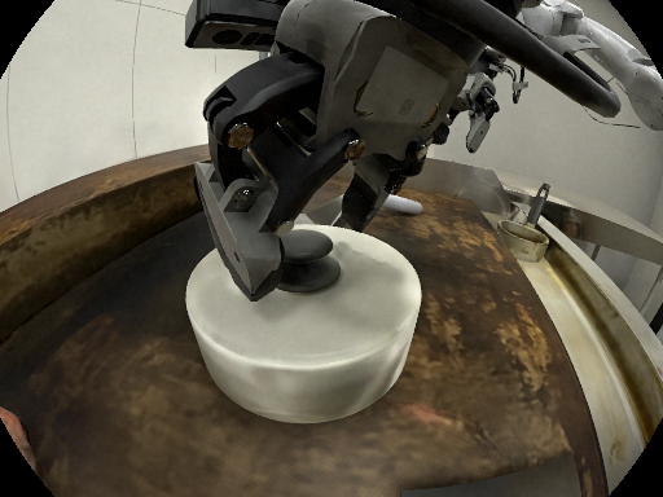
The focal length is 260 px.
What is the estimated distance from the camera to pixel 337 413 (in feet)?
0.379

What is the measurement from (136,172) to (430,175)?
0.594 meters

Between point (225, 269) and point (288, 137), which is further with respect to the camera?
point (225, 269)

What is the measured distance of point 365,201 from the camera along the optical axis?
0.482 feet

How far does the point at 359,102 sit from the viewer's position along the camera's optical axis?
6.2cm

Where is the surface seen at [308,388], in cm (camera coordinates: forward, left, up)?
(10.1, 1.0, -6.2)

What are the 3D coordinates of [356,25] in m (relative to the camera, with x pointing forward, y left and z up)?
(0.042, -0.006, 0.050)

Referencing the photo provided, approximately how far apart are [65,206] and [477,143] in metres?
0.500

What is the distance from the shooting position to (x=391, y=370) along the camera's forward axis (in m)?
0.124

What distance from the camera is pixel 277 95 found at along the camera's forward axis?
0.179 ft

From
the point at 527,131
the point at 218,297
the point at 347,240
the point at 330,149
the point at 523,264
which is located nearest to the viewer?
the point at 330,149

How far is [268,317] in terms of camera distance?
0.116 meters

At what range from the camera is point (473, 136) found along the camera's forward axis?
0.265 meters

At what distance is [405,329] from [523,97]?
168.0 cm

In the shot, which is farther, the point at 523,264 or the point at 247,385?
the point at 523,264

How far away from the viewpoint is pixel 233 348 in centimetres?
9.8

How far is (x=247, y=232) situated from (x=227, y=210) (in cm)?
1.0
